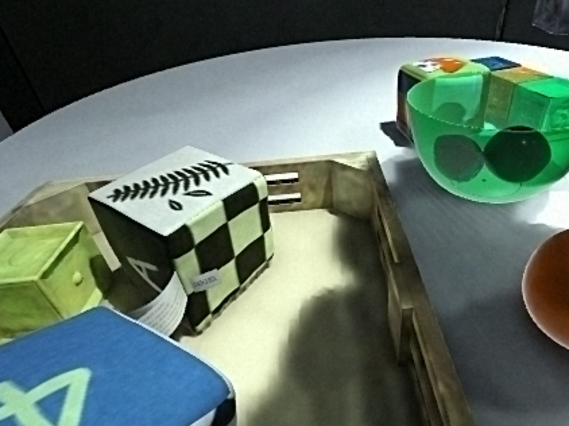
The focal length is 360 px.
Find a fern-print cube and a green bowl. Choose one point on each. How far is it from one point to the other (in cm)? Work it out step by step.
Fern-print cube: pixel (189, 244), depth ≈ 19.1 cm
Green bowl: pixel (564, 119), depth ≈ 32.1 cm
Difference in the image plane ≈ 30.2 cm
Depth difference = 32.1 - 19.1 = 13.0 cm
Total distance = sqrt(difference in the image plane^2 + depth difference^2) = sqrt(30.2^2 + 13.0^2) = 32.9 cm
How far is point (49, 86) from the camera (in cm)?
100.9
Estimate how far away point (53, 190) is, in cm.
28.9
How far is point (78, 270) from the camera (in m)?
0.236
